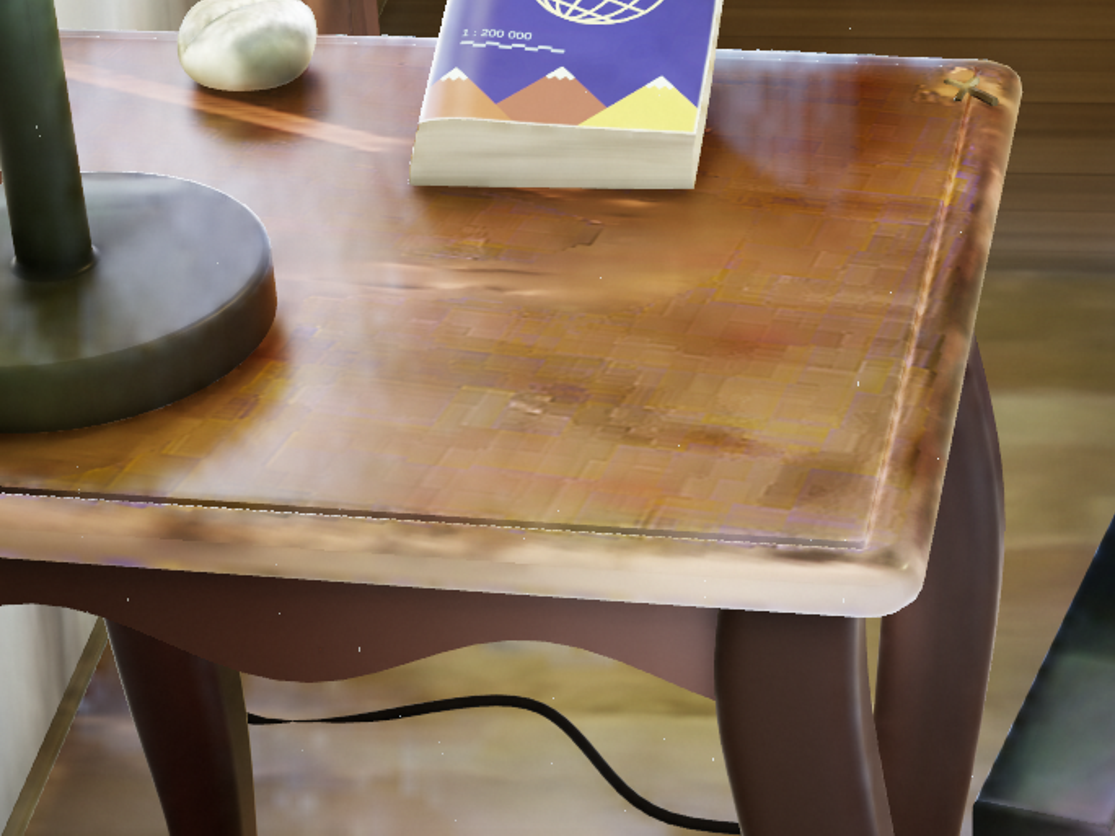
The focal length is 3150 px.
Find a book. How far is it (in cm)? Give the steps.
Pixel: (540, 38)
Edges: (438, 40), (716, 43)
Apparent size = √((716 - 438)² + (43 - 40)²) = 278 px
Real size ≈ 10.4 cm
Distance from the camera = focal length · real size / apparent size = 3150 · 10.4 / 278 = 117.8 cm
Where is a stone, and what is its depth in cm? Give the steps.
Pixel: (237, 48)
Edges: (178, 40), (315, 40)
Apparent size = 315 - 178 = 137 px
Real size ≈ 5.4 cm
Distance from the camera = focal length · real size / apparent size = 3150 · 5.4 / 137 = 124.2 cm
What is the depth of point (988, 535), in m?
1.30
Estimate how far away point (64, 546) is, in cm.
98.2
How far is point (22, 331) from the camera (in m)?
1.03
